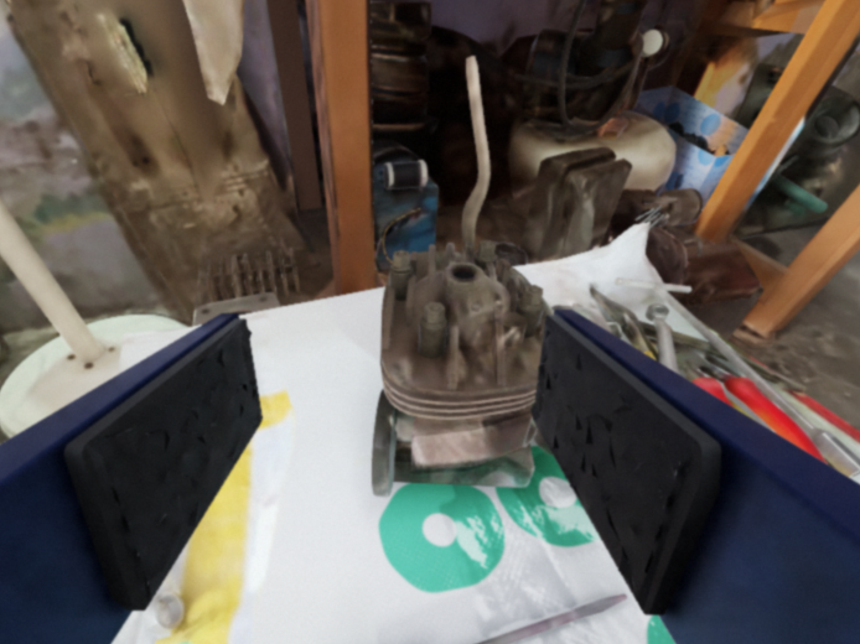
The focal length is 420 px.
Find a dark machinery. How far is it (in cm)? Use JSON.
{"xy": [604, 78], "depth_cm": 66.3}
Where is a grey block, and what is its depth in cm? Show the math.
Location: (564, 193)
Opposite edges: (532, 196), (611, 215)
Span in the image = sqrt((611 - 532)**2 + (215 - 196)**2) = 81 px
Physical span ~ 12.5 cm
Depth = focal length * physical span / span in the image = 420 * 12.5 / 81 = 64.8 cm
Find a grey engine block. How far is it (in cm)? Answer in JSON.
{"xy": [435, 304], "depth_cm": 22.7}
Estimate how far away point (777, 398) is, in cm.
38.5
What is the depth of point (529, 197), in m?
0.842
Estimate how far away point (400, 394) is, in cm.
23.4
